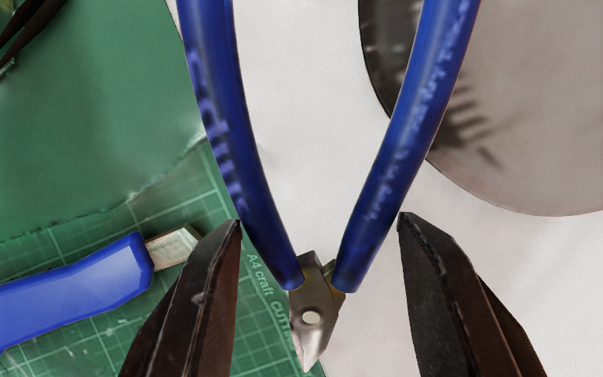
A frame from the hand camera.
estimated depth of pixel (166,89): 20 centimetres
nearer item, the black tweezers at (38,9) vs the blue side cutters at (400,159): the blue side cutters
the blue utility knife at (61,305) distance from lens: 20 centimetres
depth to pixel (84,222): 21 centimetres
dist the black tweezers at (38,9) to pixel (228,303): 19 centimetres
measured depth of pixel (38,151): 21 centimetres
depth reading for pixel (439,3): 7 centimetres
